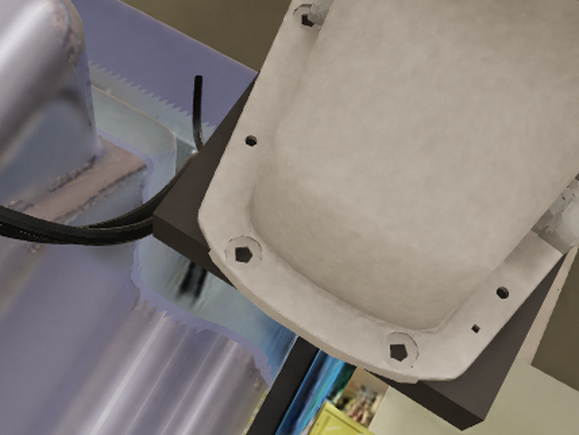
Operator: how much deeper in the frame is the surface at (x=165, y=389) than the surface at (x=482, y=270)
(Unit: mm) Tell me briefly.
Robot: I'd say 384 mm.
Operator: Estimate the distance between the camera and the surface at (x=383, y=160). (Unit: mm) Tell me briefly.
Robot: The camera is 317 mm from the surface at (x=383, y=160).
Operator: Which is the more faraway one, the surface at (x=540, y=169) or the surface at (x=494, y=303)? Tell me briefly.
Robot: My answer is the surface at (x=494, y=303).
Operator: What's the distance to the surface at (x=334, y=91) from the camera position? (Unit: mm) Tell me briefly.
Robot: That's 324 mm.
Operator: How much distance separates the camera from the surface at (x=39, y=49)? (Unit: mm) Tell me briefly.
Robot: I'd estimate 402 mm.
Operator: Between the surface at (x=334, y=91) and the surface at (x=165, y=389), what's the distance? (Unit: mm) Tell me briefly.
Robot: Roughly 452 mm.
